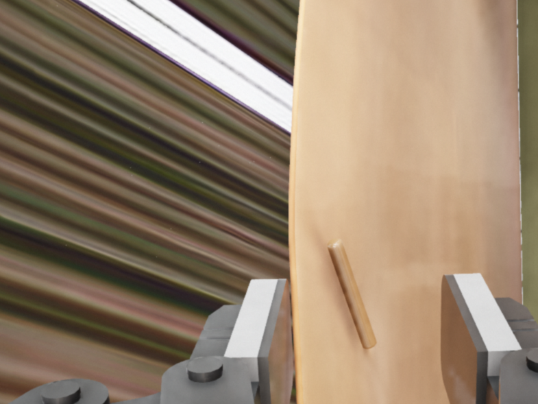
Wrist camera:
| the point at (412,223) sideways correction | Right: 0.016 m. |
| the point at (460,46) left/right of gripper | Right. |
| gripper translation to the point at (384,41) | Right: 0.007 m / up: 0.046 m / forward: 0.096 m. |
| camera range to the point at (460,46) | 0.321 m. |
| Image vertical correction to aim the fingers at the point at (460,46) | Up. |
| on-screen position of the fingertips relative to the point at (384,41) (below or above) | Below. |
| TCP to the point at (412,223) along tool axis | 0.090 m. |
